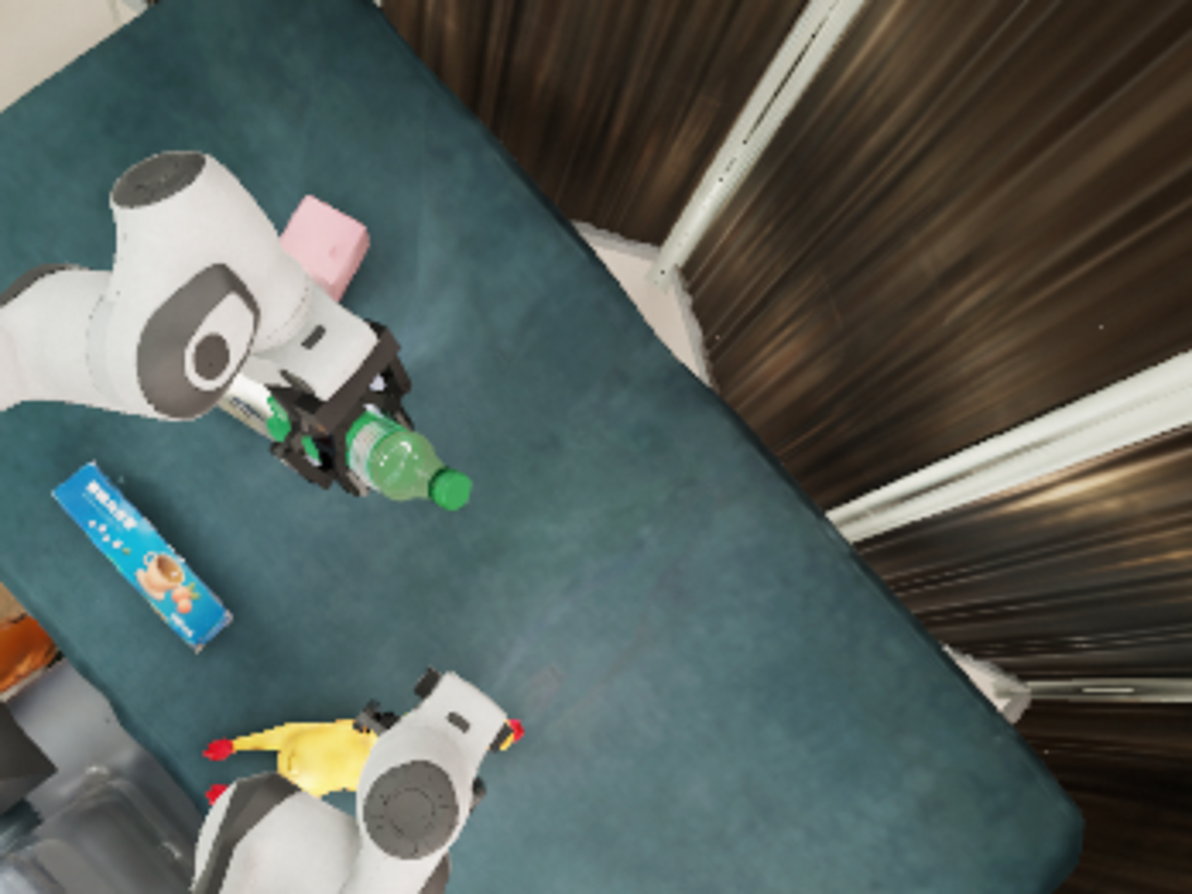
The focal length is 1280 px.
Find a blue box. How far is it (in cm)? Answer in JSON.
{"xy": [179, 614], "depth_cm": 129.5}
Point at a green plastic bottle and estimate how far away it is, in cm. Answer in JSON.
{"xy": [381, 450], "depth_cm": 108.3}
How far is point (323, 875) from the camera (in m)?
0.945
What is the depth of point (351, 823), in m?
0.980
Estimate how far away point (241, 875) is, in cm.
89.6
